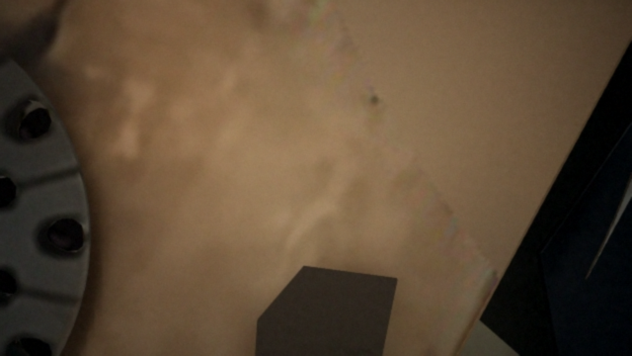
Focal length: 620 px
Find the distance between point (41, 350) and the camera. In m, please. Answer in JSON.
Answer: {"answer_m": 0.174}
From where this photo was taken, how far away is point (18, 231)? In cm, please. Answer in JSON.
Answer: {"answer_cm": 15.8}
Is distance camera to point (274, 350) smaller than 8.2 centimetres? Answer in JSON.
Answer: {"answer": false}
